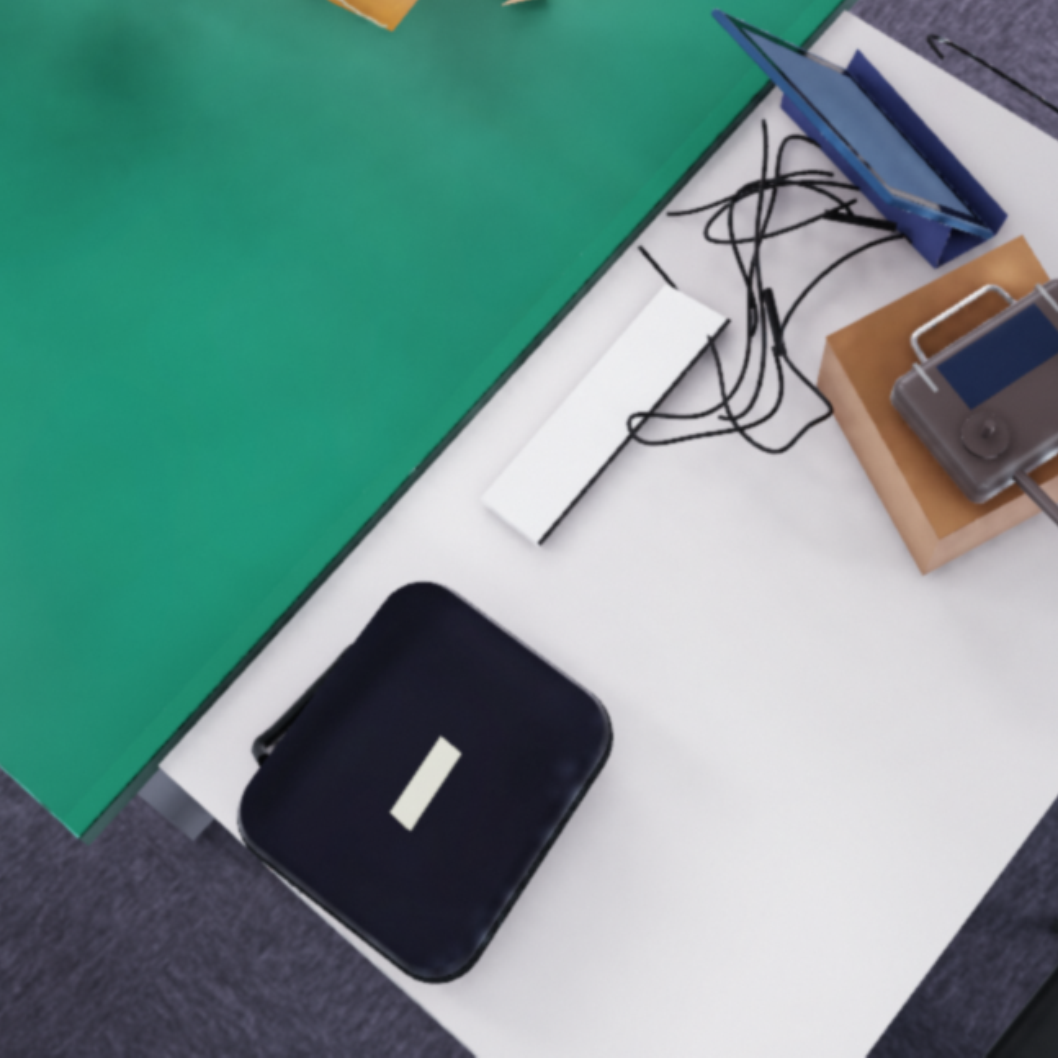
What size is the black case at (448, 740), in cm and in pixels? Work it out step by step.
True span ≈ 27.4 cm
Endpoints: (323, 909), (522, 641)
Span in pixels = √((522 − 323)² + (909 − 641)²) = 334 px
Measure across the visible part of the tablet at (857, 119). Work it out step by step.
True span ≈ 9.3 cm
Endpoints: (823, 152), (892, 86)
Span in pixels = √((892 − 823)² + (152 − 86)²) = 95 px
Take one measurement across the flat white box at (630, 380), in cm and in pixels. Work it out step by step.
True span ≈ 28.0 cm
Endpoints: (508, 524), (698, 302)
Span in pixels = √((698 − 508)² + (524 − 302)²) = 292 px
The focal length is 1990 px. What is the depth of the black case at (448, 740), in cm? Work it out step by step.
Depth = focal length × true span / span in pixels = 1990 × 27.4 / 334 = 163.3 cm
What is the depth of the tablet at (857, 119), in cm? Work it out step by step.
Depth = focal length × true span / span in pixels = 1990 × 9.3 / 95 = 194.8 cm
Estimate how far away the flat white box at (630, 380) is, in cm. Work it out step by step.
Depth = focal length × true span / span in pixels = 1990 × 28.0 / 292 = 190.8 cm
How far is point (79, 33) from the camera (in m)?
2.02
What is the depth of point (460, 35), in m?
2.00
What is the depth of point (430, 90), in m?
1.97
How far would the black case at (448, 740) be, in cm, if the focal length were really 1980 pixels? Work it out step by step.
Depth = focal length × true span / span in pixels = 1980 × 27.4 / 334 = 162.4 cm
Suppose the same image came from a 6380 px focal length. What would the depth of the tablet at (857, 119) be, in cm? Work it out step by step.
Depth = focal length × true span / span in pixels = 6380 × 9.3 / 95 = 624.6 cm
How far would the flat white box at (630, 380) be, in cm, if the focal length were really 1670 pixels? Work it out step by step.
Depth = focal length × true span / span in pixels = 1670 × 28.0 / 292 = 160.1 cm
